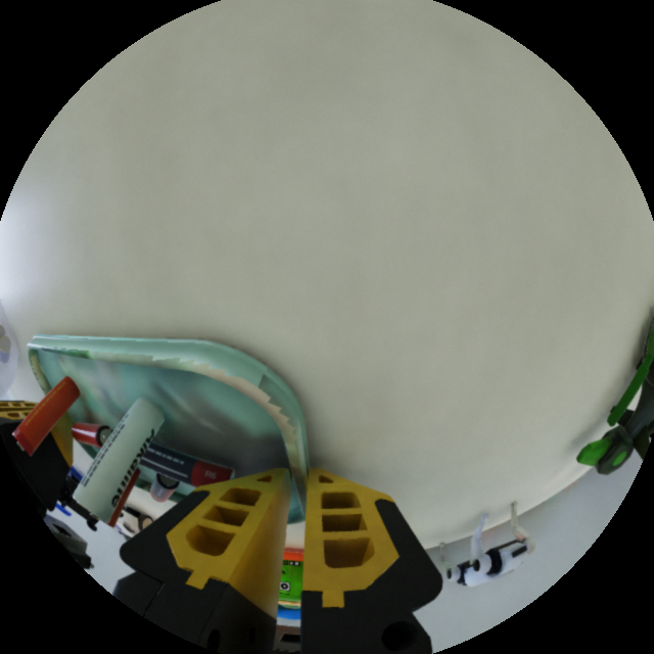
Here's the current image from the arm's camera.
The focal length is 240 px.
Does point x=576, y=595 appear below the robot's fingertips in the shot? yes
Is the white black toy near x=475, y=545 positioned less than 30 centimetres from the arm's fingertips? yes
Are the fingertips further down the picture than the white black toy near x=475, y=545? no
